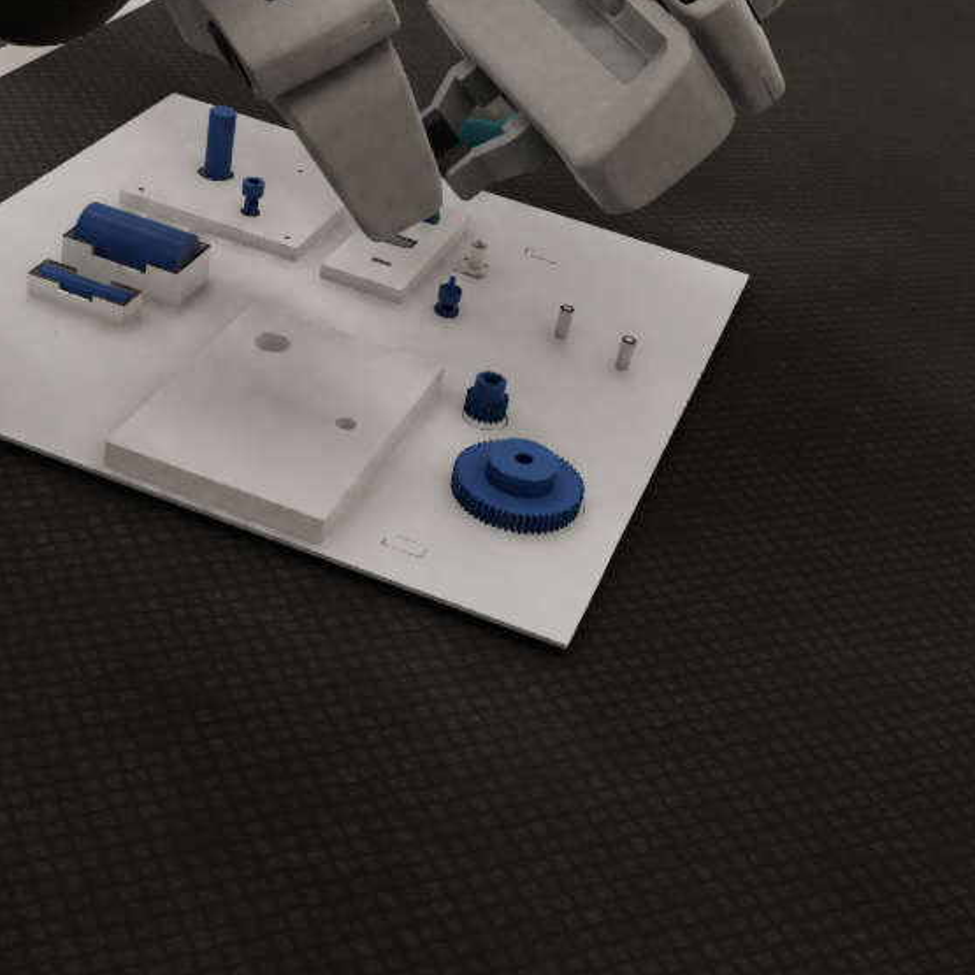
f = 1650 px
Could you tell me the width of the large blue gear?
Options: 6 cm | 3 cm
6 cm
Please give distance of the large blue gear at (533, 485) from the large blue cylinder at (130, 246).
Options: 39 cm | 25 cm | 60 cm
25 cm
